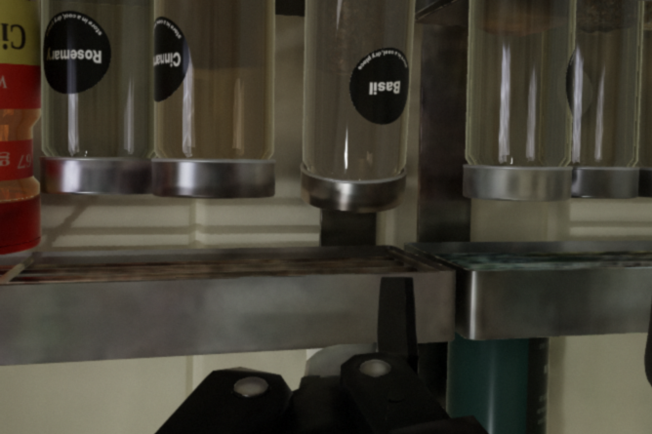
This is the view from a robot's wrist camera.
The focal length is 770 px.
What is the full left/right, up/down, forward/back move of the jaws toward the point at column 73, row 404? In mm, please.
Left by 161 mm, down by 103 mm and forward by 133 mm.
Estimate how much forward motion is left before the fingertips draw even with the point at column 575, row 237. In mm, please.
206 mm.
